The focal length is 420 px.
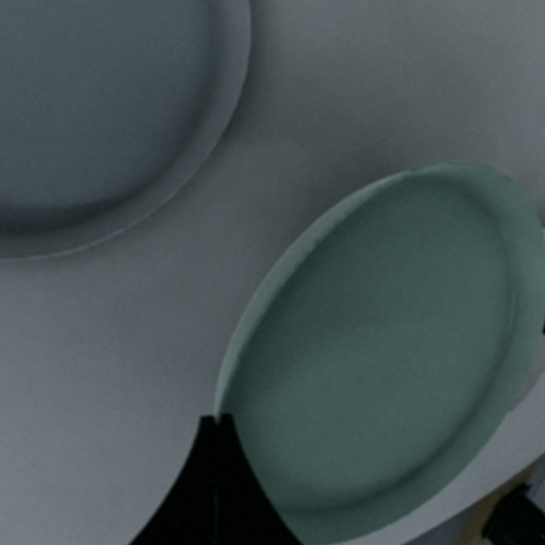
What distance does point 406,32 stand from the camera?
20.9 centimetres

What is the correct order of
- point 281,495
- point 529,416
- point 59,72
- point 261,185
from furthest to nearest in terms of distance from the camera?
1. point 529,416
2. point 261,185
3. point 281,495
4. point 59,72

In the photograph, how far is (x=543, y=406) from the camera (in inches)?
17.75

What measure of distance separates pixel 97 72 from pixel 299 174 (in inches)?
4.25

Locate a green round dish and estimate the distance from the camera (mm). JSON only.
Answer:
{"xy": [440, 253], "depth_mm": 167}

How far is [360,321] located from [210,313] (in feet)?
0.265

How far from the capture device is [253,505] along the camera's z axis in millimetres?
89

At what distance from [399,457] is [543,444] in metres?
0.492

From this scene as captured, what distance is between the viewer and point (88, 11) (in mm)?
138

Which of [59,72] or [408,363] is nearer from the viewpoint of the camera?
[59,72]

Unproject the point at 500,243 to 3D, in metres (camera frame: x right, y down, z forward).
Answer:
(0.113, -0.013, 0.186)

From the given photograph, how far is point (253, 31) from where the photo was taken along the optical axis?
17.3cm

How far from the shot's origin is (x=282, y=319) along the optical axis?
0.142m

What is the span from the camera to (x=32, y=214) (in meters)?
0.154

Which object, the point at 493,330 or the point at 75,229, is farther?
the point at 493,330

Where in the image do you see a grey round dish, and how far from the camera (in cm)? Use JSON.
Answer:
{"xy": [23, 8], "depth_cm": 12.5}

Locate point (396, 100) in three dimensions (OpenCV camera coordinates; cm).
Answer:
(7.3, -9.7, 21.8)

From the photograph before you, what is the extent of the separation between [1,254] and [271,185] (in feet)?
0.416

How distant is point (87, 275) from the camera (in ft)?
0.570
